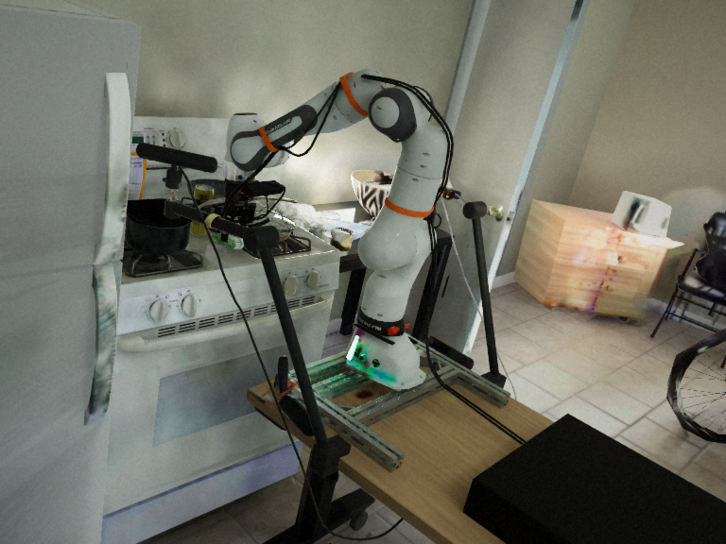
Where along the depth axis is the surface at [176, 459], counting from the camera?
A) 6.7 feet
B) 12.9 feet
A
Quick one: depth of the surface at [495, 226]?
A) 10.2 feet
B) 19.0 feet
A
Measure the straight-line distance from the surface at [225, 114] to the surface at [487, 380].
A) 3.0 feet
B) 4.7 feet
B
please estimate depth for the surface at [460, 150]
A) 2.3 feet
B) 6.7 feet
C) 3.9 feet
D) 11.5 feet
D
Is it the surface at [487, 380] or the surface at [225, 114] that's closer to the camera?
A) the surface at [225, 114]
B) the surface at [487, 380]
B
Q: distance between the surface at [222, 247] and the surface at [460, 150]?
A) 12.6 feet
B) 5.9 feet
B
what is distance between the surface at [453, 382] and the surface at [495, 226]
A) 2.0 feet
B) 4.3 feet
B
